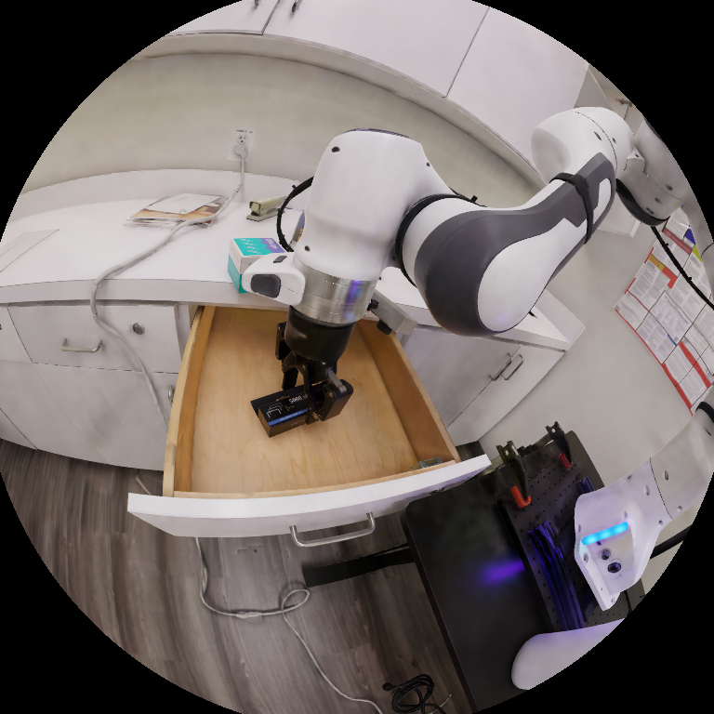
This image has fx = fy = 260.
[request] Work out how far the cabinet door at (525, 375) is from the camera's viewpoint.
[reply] About 34.9 inches.
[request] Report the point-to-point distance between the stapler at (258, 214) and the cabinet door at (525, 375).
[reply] About 42.6 inches.
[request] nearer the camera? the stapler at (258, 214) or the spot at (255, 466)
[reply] The spot at (255, 466).
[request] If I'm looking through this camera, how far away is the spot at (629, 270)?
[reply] About 22.7 inches.
